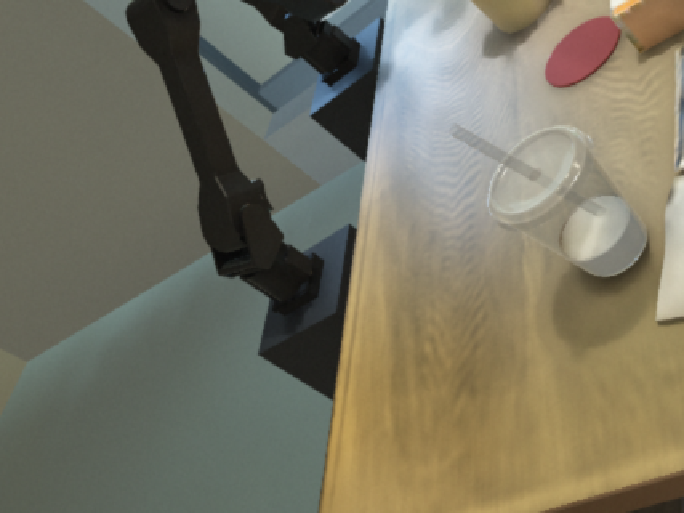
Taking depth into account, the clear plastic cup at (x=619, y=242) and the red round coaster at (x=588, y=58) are 0.287 metres apart.
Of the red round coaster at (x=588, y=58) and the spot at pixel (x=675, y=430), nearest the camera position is the spot at pixel (x=675, y=430).
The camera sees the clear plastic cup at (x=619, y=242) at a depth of 0.644 metres.
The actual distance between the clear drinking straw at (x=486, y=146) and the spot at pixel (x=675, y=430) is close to 0.233 metres.
